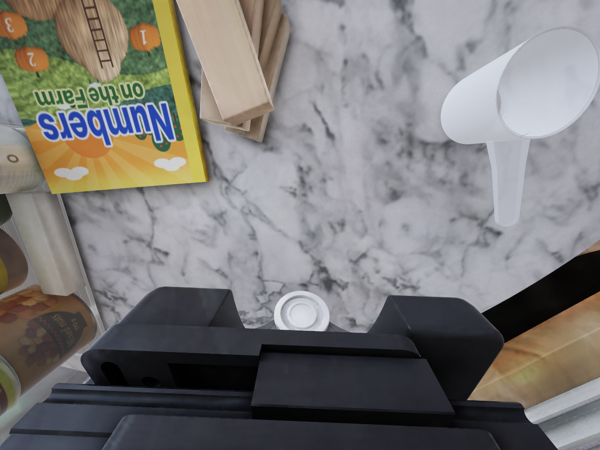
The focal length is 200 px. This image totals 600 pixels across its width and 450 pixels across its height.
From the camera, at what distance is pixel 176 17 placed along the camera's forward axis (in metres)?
0.137

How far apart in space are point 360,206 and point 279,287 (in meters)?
0.109

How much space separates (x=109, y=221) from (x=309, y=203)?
0.616ft

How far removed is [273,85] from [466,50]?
0.430ft

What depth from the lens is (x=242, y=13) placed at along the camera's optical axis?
0.306 ft

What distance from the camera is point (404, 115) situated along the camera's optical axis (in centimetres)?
14.7

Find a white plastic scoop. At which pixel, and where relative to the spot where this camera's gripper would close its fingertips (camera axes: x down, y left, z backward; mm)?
[569, 71], offset (-153, -141, 45)

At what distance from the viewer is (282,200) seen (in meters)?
0.171

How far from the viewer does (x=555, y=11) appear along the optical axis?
12.5cm

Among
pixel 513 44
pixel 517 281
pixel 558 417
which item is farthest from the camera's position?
pixel 558 417

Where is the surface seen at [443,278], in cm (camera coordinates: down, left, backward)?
(4.9, -13.1, -18.2)

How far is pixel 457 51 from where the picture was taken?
0.134 meters

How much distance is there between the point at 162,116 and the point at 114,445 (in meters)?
0.186

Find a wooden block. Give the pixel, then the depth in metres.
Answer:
(246, 84), 0.094 metres

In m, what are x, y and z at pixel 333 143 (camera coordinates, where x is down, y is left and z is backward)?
(-0.063, -0.026, -0.155)

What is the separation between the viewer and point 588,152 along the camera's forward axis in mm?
146

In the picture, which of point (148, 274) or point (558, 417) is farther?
point (558, 417)

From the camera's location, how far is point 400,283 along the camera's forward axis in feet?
0.611

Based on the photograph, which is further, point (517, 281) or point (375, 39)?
point (517, 281)
